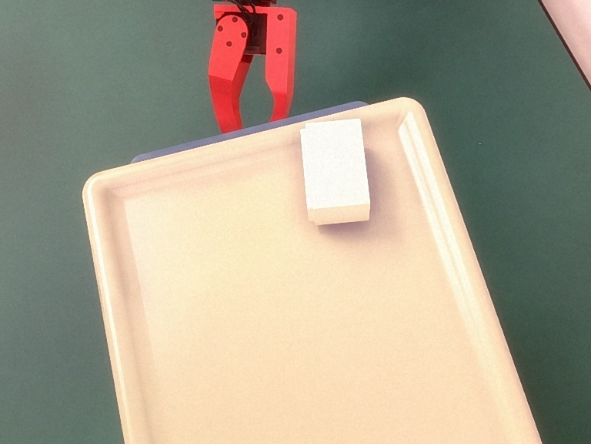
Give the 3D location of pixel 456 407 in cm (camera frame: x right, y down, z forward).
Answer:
(5.2, 5.9, 25.2)

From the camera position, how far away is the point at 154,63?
0.498m

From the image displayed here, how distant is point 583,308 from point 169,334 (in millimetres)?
257

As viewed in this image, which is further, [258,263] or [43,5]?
[43,5]

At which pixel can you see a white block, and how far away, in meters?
[331,186], 0.261 meters

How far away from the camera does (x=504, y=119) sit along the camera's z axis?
47.1 cm

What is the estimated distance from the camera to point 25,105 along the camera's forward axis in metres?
0.493

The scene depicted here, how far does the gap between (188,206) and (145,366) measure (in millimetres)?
58

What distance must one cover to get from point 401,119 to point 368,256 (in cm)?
5.3

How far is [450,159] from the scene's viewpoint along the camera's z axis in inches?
18.27

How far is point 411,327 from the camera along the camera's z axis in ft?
0.861

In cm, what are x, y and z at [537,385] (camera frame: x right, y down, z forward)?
(12.8, 8.6, 41.5)

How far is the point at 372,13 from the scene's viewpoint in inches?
19.80

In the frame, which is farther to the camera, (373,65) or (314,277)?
(373,65)

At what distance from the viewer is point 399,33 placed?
1.629 feet

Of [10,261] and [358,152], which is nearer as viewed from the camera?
[358,152]

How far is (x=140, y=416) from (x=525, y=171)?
0.289 metres

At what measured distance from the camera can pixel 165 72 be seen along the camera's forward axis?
49.6 cm
